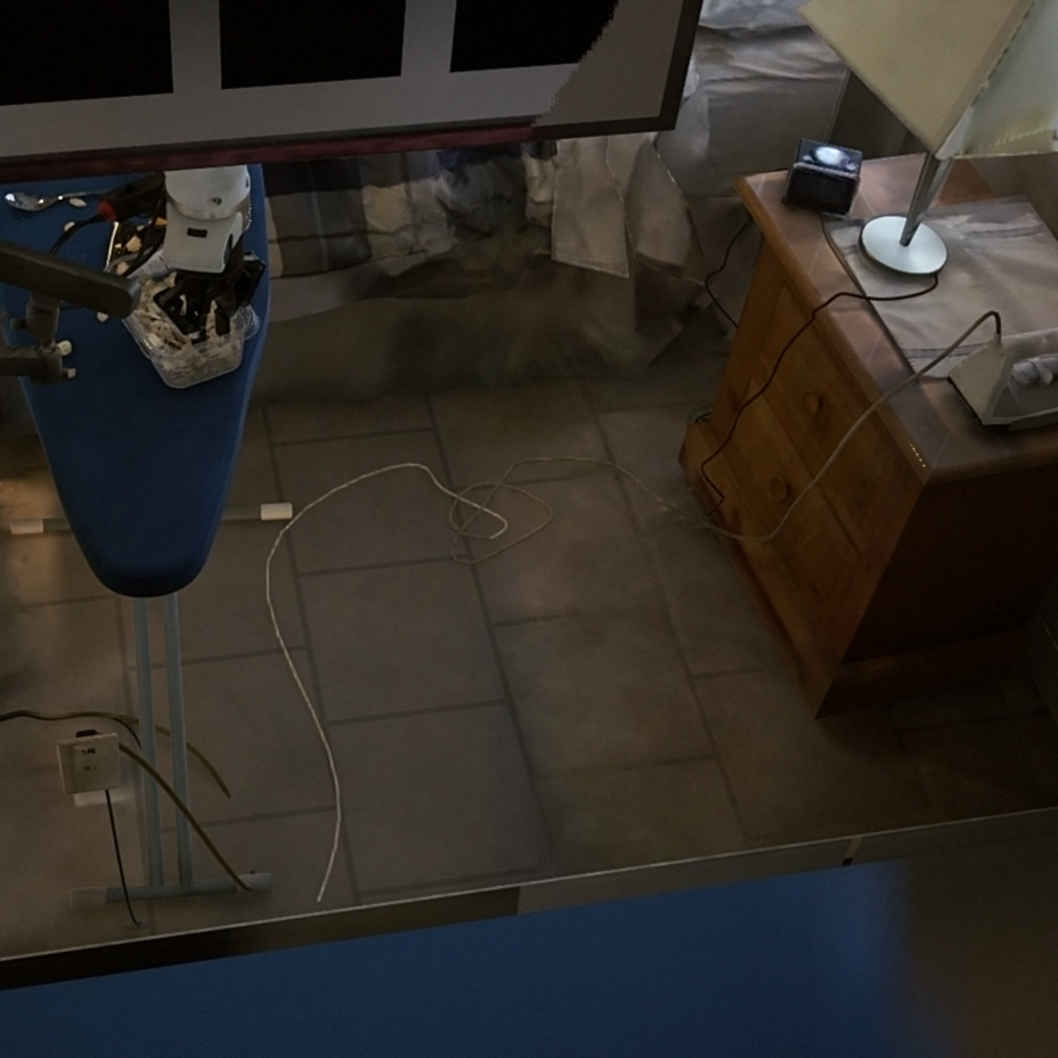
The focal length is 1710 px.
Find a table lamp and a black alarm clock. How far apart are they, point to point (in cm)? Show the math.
Table lamp: pixel (1020, 49), depth ~ 214.2 cm
Black alarm clock: pixel (833, 171), depth ~ 256.2 cm
Offset across the image ~ 13.6 cm
Depth offset = 256.2 - 214.2 = 42.0 cm
Straight-line distance = sqrt(offset across the image**2 + depth offset**2) = sqrt(13.6**2 + 42.0**2) = 44.1 cm
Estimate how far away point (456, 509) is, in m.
3.075
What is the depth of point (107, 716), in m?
2.745
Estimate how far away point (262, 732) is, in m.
2.751
